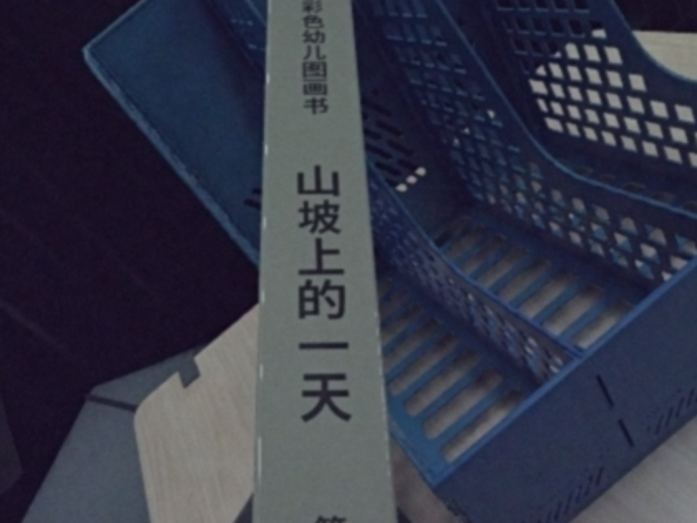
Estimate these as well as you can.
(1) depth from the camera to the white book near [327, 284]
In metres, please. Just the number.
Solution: 0.078
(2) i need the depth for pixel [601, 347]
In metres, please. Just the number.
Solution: 0.259
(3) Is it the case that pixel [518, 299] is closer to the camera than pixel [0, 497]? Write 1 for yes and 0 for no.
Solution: 1
